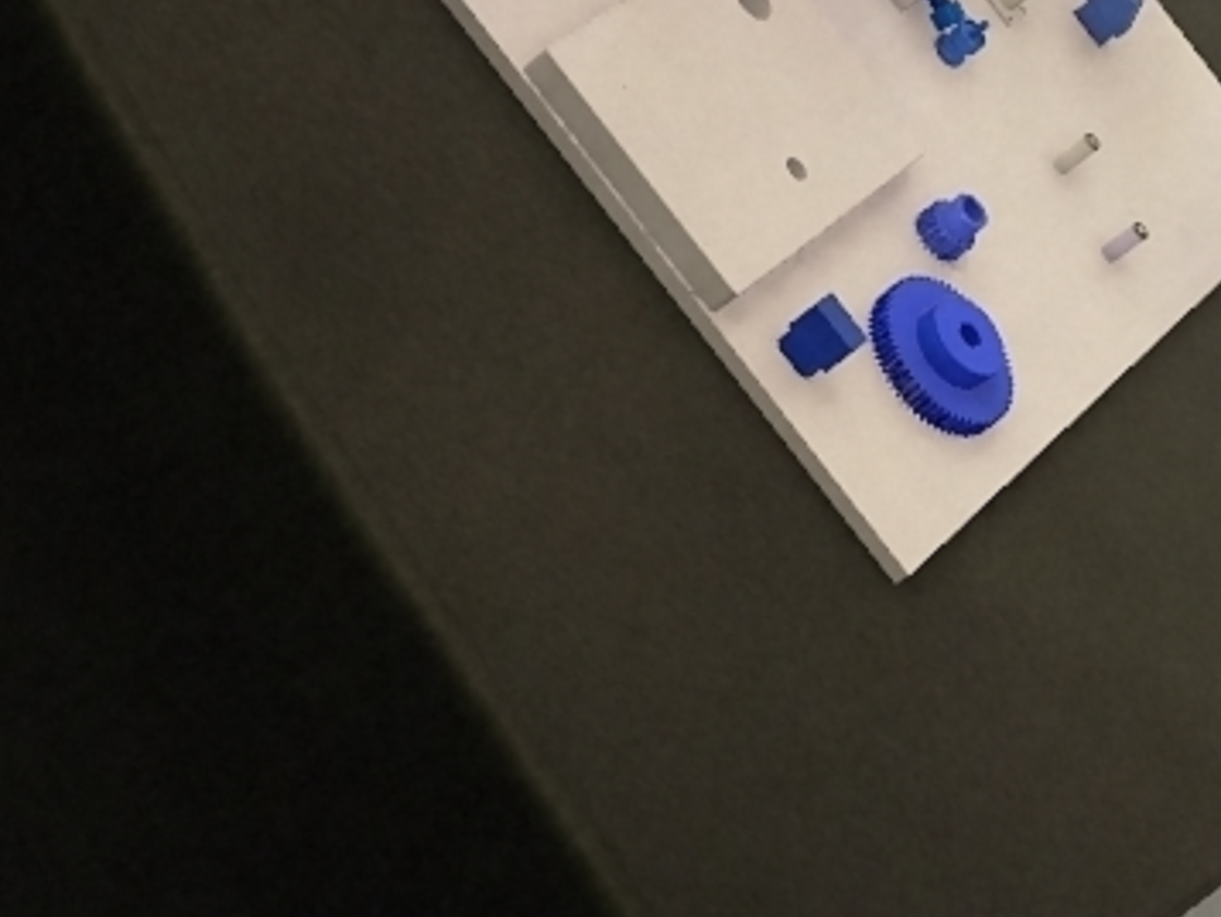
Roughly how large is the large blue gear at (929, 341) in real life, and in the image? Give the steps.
Real size ≈ 6.2 cm
Edge pixels: (885, 288), (995, 420)
Apparent size = √((995 - 885)² + (420 - 288)²) = 172 px
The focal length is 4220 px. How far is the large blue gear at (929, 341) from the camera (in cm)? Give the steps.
Depth = focal length × real size / apparent size = 4220 × 6.2 / 172 = 152.1 cm
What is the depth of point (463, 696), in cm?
128.1
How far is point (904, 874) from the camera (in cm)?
137.9
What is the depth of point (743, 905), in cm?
131.3
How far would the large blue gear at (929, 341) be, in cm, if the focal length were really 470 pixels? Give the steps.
Depth = focal length × real size / apparent size = 470 × 6.2 / 172 = 16.9 cm
